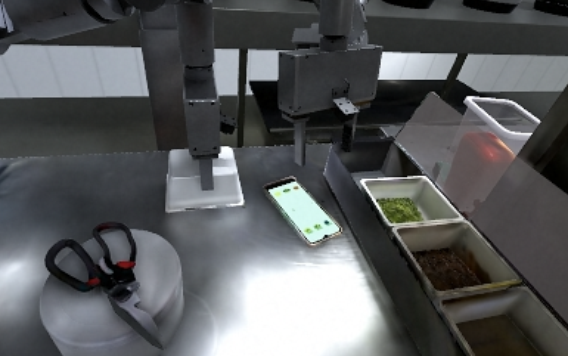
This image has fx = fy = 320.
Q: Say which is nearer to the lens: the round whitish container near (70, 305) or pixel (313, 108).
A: The round whitish container near (70, 305), I think.
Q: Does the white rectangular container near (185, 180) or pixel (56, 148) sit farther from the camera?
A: Pixel (56, 148) is further.
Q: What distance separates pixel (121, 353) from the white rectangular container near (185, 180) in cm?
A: ~25.4cm
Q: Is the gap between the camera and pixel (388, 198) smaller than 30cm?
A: no
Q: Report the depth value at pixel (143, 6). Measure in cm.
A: It's about 29.3cm away.
